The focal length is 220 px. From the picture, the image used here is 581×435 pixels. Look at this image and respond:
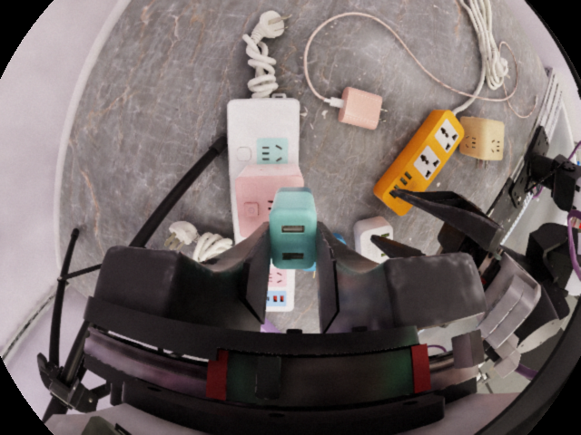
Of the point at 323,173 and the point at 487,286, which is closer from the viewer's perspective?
the point at 487,286

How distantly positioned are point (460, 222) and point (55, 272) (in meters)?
0.805

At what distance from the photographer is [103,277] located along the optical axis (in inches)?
1.29

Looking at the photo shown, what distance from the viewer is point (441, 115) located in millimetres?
216

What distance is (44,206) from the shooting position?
24.4 cm

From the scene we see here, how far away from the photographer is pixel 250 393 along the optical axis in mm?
22

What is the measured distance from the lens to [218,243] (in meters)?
0.264

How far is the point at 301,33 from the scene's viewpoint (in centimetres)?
20.1

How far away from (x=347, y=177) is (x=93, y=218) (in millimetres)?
428

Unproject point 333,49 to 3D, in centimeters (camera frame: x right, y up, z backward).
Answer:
(5.2, 20.3, -21.0)

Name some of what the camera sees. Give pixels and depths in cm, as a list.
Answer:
- tan cube socket adapter [477,135]: 21.2 cm
- small pink charger plug [359,113]: 22.0 cm
- teal cube plug [295,204]: 12.5 cm
- bundled white power cord [493,73]: 18.5 cm
- orange power strip [447,135]: 22.8 cm
- long white power strip [266,142]: 22.8 cm

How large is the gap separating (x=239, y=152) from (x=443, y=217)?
0.215 m

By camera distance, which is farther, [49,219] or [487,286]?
[49,219]

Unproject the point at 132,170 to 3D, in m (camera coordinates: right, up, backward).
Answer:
(-0.227, 0.067, -0.259)

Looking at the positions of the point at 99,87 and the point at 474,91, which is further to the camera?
the point at 474,91

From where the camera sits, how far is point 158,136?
24.3 centimetres

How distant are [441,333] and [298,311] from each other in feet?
1.428

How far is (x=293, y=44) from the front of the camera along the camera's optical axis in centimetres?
20.8
